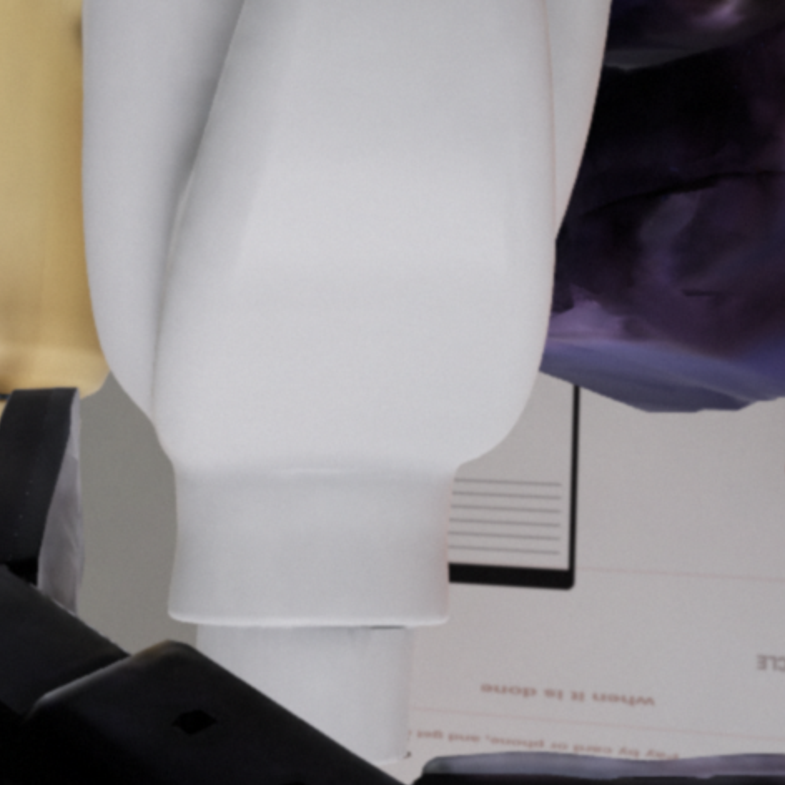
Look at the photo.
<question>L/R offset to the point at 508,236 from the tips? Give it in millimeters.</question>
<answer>19 millimeters to the right</answer>
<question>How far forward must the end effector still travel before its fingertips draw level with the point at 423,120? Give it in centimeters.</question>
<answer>approx. 6 centimeters</answer>
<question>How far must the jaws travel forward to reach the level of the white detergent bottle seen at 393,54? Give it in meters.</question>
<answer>approx. 0.06 meters</answer>
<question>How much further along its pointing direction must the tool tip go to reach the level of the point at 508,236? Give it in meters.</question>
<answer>approx. 0.06 meters</answer>
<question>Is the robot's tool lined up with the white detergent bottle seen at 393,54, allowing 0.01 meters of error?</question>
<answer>no</answer>
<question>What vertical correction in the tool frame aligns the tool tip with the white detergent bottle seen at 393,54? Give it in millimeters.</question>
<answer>29 millimeters up</answer>
